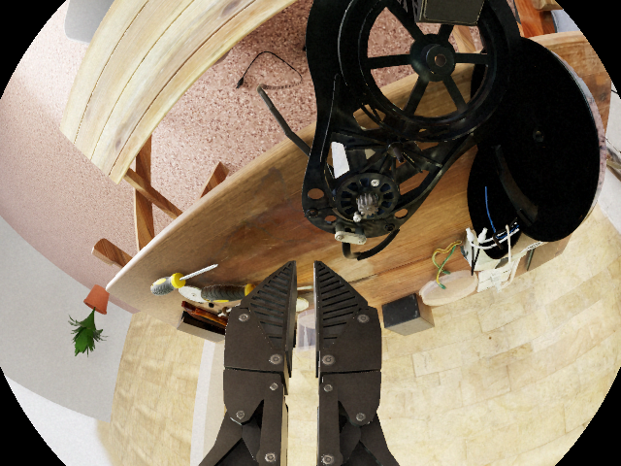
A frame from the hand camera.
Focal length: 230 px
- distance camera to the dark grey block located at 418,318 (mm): 363
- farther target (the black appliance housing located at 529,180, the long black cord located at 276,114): long black cord
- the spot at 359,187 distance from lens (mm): 127
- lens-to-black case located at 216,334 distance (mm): 482
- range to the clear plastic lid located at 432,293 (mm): 351
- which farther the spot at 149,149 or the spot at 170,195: spot at 170,195
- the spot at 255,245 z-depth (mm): 286
